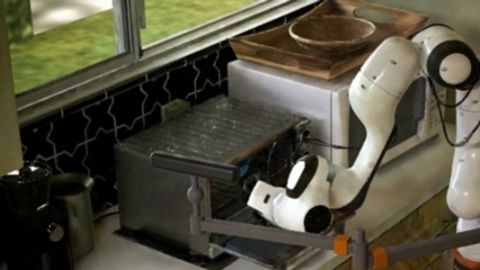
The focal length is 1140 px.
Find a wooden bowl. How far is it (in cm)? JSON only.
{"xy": [342, 41], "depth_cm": 315.8}
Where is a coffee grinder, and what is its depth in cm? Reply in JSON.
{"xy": [43, 256], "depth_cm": 264.0}
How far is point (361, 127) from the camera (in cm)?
309.9
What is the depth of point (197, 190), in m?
2.114
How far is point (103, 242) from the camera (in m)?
2.907
